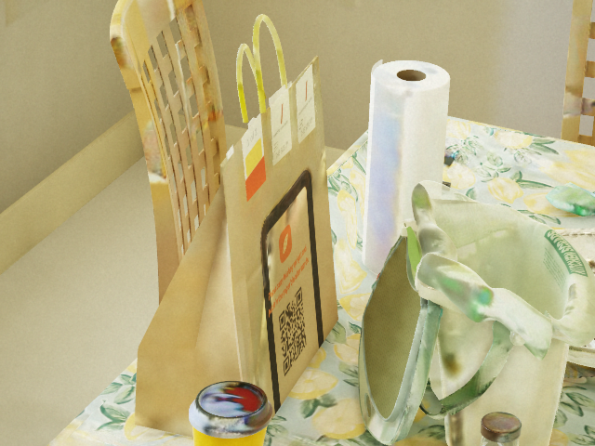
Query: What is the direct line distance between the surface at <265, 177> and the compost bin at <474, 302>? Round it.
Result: about 1 foot
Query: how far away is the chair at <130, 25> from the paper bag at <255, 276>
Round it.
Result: about 3 feet
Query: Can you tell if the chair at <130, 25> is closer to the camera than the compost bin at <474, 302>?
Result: no
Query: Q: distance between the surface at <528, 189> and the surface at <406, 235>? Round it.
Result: about 2 feet
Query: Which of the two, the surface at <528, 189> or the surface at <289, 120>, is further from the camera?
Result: the surface at <528, 189>
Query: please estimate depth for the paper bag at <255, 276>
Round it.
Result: about 8 feet
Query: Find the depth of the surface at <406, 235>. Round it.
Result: about 8 feet
